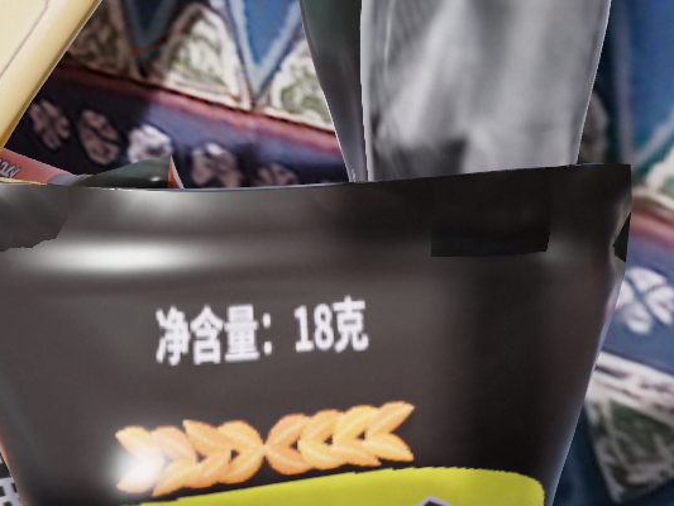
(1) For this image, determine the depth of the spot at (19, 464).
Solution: around 0.104 meters
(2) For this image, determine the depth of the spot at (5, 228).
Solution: around 0.105 meters
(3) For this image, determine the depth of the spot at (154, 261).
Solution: around 0.107 meters
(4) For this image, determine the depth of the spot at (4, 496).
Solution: around 0.138 meters
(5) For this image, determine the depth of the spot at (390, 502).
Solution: around 0.108 meters
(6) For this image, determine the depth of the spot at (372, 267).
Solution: around 0.111 meters
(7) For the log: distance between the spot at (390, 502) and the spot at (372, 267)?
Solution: around 0.031 meters
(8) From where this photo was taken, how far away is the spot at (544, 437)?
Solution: around 0.111 meters
